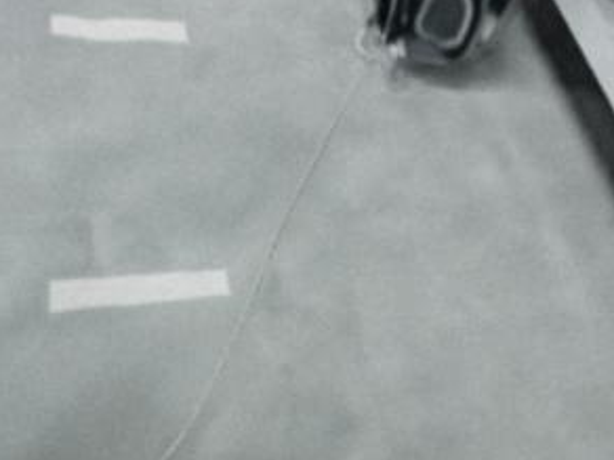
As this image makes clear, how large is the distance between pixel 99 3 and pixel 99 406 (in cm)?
80.3

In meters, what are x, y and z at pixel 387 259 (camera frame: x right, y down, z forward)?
(0.148, 0.062, 0.837)

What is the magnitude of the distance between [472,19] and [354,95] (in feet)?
0.897

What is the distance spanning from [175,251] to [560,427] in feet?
2.287

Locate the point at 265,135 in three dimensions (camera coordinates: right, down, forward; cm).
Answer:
(-7.5, -17.0, 92.4)

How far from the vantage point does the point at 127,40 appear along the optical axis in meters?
0.974

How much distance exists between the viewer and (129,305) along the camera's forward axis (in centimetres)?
70.5

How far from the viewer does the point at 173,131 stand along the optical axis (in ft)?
2.907

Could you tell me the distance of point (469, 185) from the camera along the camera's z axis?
965 mm

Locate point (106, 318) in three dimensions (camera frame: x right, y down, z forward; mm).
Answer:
(-295, 138, 689)

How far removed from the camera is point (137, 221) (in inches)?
30.68

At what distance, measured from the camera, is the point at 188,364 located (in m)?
0.677

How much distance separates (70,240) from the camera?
2.429 feet

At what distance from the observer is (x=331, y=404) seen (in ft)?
2.251

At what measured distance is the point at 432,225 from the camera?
0.895 meters
